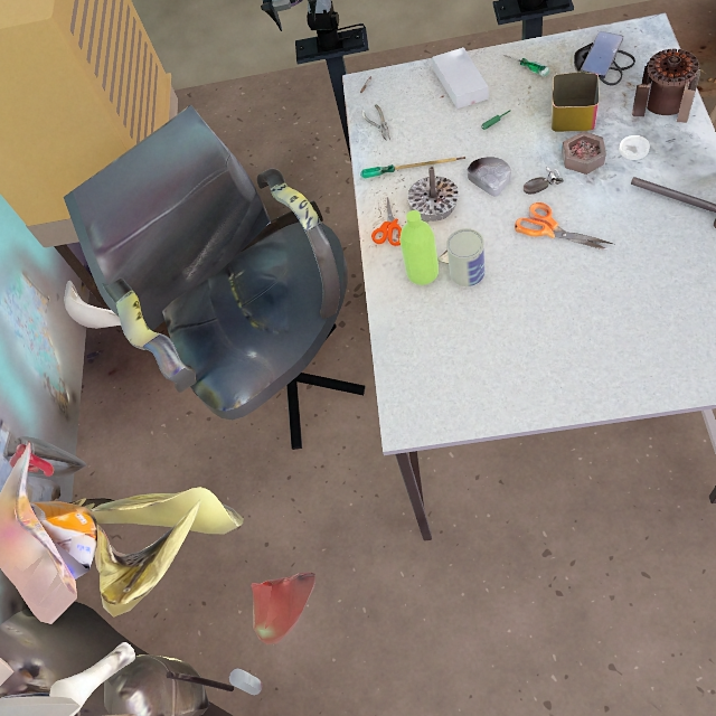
**Range to the green bottle near 423,241?
1) 5.9 feet
2) 3.6 feet**
1

**I need the actual distance from the green bottle near 423,241 to the blue-grey rectangular slab near 606,53, not the on-screen one.
1) 1.4 feet
2) 6.3 feet
3) 0.6 feet
4) 2.9 feet**
4

**Straight-line distance, the point at 110,99 to the point at 613,219?
1) 4.8 feet
2) 3.0 feet**
1

**From this vantage point, how far off is the grey rounded block near 490,172?
1) 2.0 feet
2) 3.7 feet
3) 6.8 feet**
3

